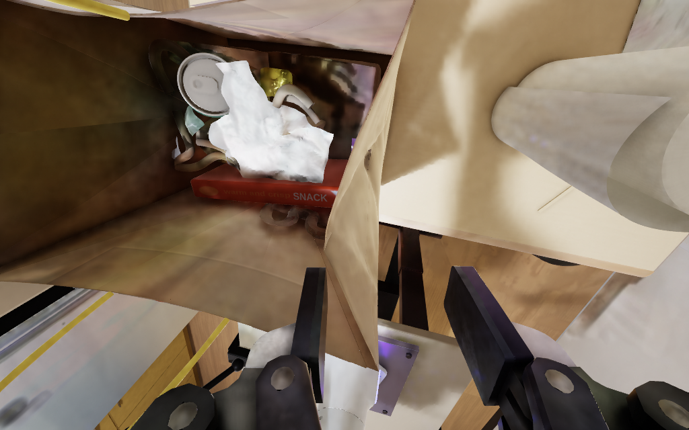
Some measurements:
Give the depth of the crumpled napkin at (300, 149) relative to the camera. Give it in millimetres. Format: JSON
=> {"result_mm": 269}
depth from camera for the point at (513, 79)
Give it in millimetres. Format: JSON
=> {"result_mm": 390}
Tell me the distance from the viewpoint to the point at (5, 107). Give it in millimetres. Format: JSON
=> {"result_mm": 162}
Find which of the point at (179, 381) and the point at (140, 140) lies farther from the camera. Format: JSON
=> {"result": "point at (140, 140)"}
